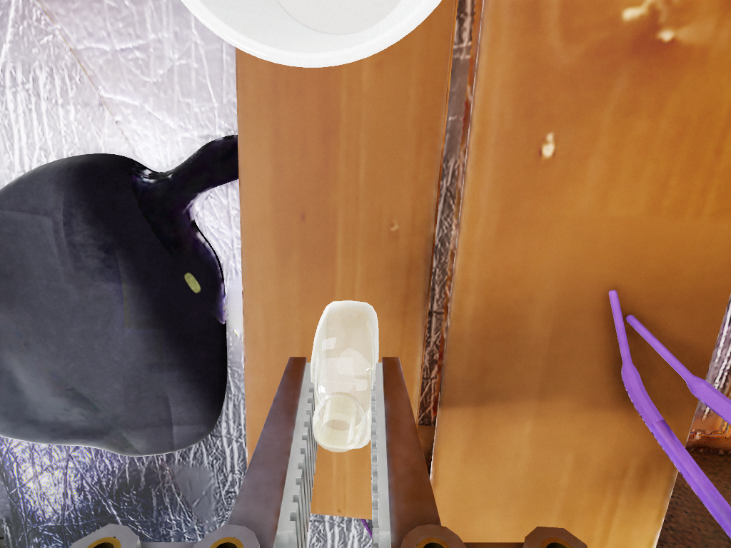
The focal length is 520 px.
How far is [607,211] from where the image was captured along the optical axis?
132 mm

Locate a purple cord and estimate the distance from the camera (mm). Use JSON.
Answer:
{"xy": [707, 392], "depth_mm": 122}

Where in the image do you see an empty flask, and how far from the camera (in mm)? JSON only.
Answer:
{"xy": [340, 382], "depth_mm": 131}

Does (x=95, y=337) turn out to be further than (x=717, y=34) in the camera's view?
Yes

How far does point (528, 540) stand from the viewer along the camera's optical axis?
8.6cm

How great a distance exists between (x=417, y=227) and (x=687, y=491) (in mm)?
188

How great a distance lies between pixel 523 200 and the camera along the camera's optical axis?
0.132 m

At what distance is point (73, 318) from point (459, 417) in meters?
0.197

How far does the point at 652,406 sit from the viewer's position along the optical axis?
131 mm

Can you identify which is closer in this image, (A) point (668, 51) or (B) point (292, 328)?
(A) point (668, 51)

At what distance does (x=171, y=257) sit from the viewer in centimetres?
24.3

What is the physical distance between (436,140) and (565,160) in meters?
0.057

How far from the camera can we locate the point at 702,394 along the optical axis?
0.402 ft

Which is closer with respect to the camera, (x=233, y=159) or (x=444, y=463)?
(x=444, y=463)

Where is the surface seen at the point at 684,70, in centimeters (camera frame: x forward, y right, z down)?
(12.0, 7.4, -4.7)

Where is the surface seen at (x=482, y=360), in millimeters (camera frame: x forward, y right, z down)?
(148, 34, 25)

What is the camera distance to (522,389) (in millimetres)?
150

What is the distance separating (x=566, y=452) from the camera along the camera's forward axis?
0.157 metres

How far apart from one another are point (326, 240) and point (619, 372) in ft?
0.343
